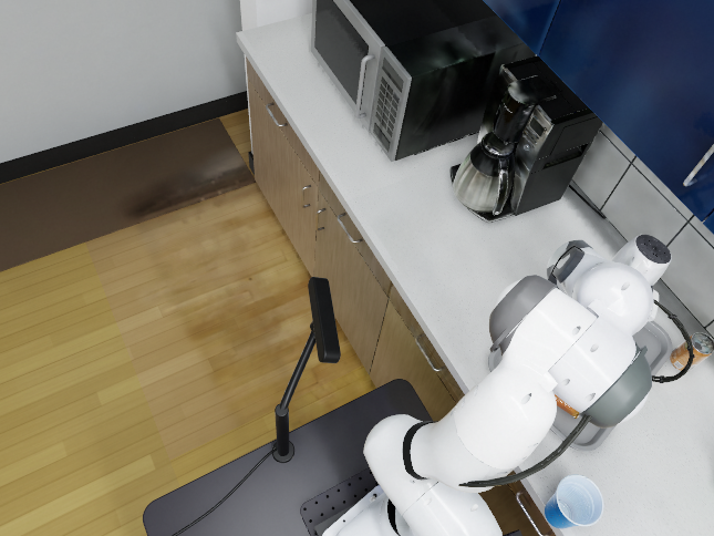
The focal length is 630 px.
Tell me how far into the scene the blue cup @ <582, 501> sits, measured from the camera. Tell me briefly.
Depth: 1.27 m.
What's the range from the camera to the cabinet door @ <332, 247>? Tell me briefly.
2.05 m.
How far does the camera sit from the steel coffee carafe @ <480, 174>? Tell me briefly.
1.60 m.
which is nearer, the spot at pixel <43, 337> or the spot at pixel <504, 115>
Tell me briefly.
The nearer one is the spot at pixel <504, 115>.
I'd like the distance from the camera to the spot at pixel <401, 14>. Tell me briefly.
Maybe 1.61 m.
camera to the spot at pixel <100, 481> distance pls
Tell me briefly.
I'd estimate 2.08 m.
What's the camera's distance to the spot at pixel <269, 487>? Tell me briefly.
Depth: 1.33 m.
